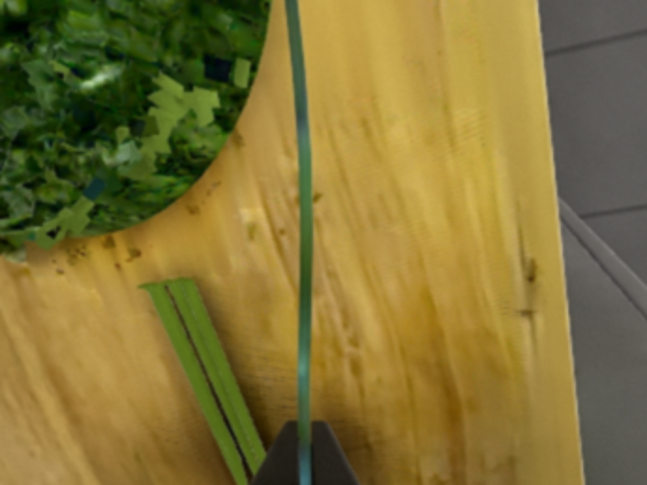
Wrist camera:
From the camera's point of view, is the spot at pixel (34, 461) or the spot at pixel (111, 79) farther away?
The spot at pixel (34, 461).
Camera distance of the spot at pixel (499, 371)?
~6.8 inches.
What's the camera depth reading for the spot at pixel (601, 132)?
~37.6 inches.
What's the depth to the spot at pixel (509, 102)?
~5.5 inches.
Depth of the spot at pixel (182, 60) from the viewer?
~5.2 inches.
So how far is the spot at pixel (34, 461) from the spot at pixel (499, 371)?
~7.9 inches.
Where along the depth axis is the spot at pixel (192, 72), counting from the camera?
~5.3 inches.
